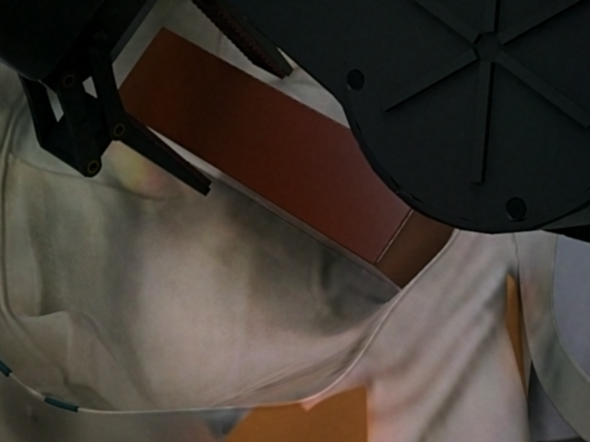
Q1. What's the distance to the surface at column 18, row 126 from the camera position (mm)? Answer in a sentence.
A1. The depth is 706 millimeters.

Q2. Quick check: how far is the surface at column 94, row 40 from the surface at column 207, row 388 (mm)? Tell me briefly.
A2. About 173 millimeters, straight-line.

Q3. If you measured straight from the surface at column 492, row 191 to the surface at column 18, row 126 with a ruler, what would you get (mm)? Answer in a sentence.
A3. They're about 490 millimeters apart.

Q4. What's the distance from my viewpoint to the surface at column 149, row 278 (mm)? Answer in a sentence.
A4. It's roughly 696 millimeters from the lens.

